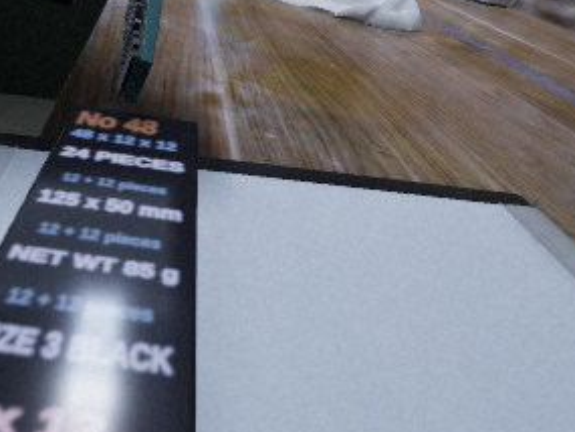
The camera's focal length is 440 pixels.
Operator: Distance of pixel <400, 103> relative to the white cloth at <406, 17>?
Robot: 28.5 centimetres
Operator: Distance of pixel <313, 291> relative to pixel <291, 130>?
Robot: 16.2 centimetres
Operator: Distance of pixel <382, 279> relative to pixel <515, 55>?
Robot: 55.8 centimetres
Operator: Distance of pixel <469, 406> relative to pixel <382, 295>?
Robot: 4.3 centimetres
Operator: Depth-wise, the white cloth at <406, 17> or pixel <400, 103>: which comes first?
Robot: Pixel <400, 103>
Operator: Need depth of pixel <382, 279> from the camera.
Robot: 18.2 centimetres
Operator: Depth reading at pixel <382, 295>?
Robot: 17.5 centimetres
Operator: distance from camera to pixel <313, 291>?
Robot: 16.4 centimetres
